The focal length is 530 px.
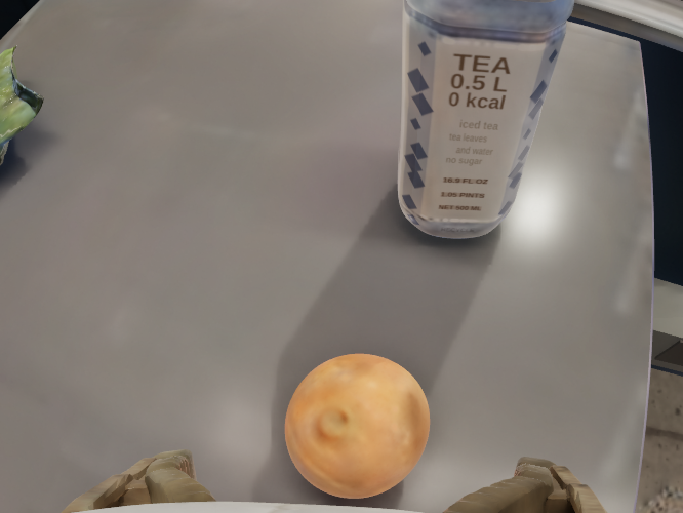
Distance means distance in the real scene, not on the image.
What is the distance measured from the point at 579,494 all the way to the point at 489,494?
0.025m

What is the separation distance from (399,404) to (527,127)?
0.121m

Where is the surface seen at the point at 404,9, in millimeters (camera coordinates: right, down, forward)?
(21, -89, 175)

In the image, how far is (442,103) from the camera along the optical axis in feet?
0.627

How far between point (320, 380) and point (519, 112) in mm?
126

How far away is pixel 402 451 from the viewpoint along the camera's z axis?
0.577 feet

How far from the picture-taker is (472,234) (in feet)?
0.868

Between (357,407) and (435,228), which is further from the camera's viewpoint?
(435,228)

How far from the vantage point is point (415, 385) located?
0.630ft

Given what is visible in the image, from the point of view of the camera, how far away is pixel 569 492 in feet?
0.348

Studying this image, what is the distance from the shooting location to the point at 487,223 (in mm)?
254

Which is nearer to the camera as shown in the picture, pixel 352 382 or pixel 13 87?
pixel 352 382

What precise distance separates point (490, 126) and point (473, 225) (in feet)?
0.224

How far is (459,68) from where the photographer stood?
0.175m

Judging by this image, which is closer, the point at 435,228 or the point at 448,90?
the point at 448,90

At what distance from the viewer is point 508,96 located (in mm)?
184

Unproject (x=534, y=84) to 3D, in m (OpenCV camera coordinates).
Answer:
(0.070, -0.065, 0.179)
